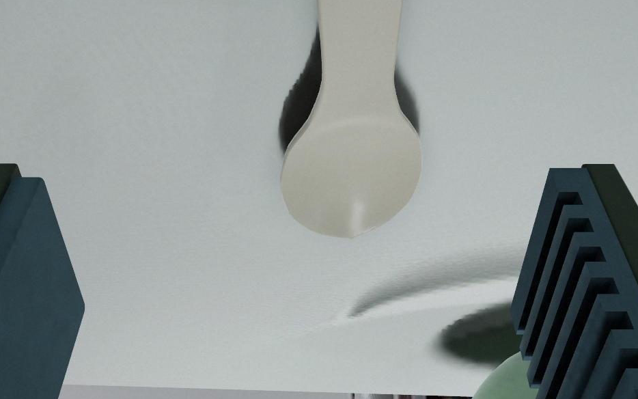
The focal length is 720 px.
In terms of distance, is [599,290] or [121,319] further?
[121,319]

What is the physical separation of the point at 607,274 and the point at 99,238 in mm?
198

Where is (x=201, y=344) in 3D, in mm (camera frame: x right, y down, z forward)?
(-58, 71, 354)

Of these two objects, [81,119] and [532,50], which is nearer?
[532,50]

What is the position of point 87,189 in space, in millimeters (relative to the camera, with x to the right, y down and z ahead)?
(-66, -3, 207)

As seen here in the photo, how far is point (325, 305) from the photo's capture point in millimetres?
302

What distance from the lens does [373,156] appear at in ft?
0.598

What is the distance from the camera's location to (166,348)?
36.1 centimetres

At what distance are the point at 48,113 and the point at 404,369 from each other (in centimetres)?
28.4

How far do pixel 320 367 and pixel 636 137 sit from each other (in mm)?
254

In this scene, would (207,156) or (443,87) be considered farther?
(207,156)

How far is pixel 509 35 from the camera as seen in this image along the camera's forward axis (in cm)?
14.9

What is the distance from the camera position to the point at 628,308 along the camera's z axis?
64mm

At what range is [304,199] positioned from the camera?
19.0cm

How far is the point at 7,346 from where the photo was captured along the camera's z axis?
0.070 metres

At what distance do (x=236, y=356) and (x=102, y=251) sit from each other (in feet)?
0.482

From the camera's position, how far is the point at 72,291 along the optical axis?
8.8 cm
